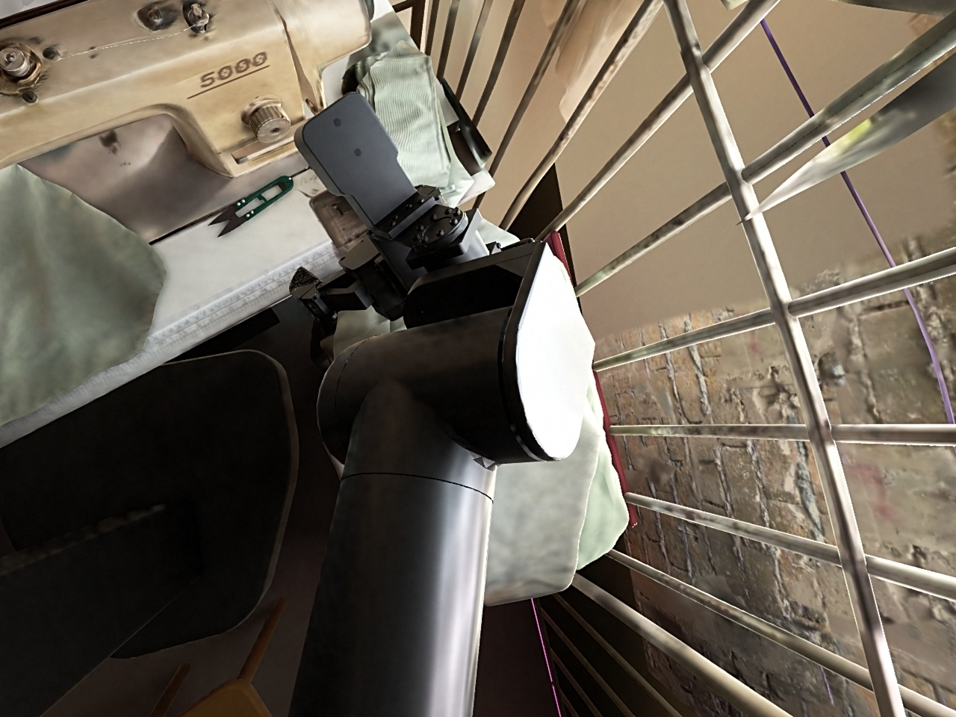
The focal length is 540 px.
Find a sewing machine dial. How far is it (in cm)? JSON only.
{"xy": [269, 118], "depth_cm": 63.1}
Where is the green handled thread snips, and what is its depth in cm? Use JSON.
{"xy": [287, 186], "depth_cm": 74.8}
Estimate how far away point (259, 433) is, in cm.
117.4
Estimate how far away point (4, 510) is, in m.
1.07
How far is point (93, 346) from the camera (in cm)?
67.9
